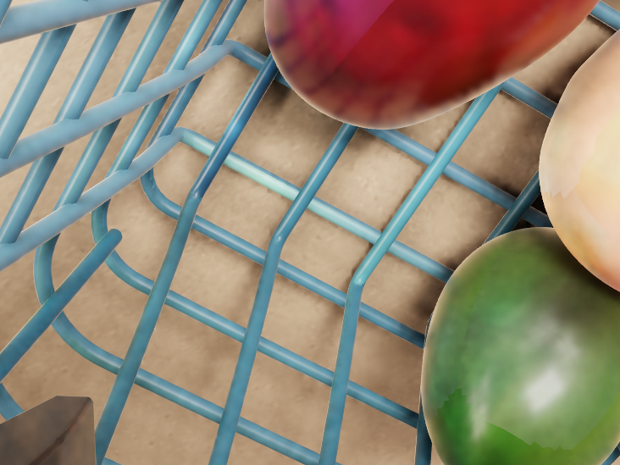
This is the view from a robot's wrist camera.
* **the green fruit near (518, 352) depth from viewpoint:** 24.9 centimetres
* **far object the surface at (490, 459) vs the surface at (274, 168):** the surface at (274, 168)
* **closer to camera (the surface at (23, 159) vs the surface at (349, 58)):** the surface at (23, 159)
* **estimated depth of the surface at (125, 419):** 33.9 centimetres
